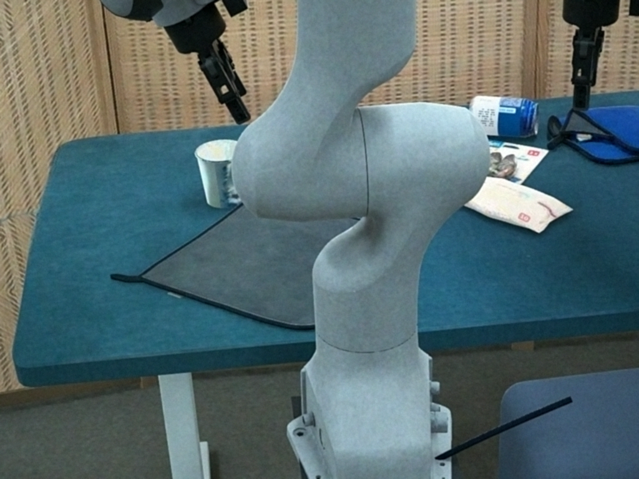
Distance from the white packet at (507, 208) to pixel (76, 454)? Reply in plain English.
Around 3.8 ft, point to point.
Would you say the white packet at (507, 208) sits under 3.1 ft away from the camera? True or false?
False
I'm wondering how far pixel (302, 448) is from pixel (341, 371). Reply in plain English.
approx 0.4 ft
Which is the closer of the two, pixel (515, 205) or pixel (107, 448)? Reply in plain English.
Pixel (515, 205), it seems.
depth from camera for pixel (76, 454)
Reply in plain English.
It's about 7.8 ft away.
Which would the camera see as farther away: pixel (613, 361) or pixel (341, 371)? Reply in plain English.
Looks like pixel (613, 361).
